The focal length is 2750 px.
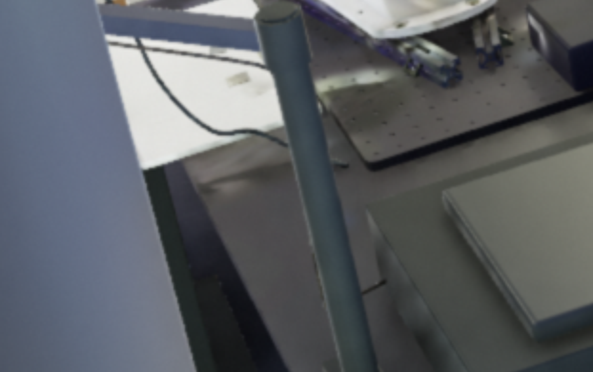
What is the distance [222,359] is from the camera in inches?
159.24

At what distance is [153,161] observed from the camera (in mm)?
2778

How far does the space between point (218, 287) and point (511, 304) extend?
194.7 centimetres

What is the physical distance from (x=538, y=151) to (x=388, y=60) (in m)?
0.390

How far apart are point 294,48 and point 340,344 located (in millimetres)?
291

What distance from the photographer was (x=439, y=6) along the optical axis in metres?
2.828

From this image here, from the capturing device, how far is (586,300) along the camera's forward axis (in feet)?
7.380

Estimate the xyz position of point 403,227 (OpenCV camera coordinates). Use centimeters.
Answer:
(9.4, 3.7, 243.3)

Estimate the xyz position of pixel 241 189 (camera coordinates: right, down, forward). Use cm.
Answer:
(-5.4, 0.4, 271.3)

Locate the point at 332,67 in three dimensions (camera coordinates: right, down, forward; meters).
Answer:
(0.038, -0.123, 2.862)

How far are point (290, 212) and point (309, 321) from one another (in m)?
0.190

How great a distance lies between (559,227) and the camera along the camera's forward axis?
92.41 inches

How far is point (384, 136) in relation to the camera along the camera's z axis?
2725mm

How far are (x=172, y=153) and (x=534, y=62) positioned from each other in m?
0.379

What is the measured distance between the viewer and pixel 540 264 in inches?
90.81

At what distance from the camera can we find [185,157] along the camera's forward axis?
9.143 ft

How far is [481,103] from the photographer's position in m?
2.741
